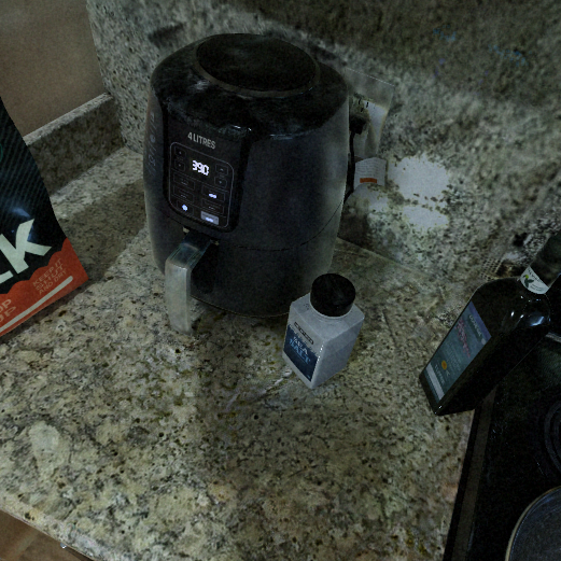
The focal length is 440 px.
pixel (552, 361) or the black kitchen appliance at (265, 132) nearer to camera the black kitchen appliance at (265, 132)
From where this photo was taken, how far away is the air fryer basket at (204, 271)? 64.2 cm
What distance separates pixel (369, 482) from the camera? 54.2 cm
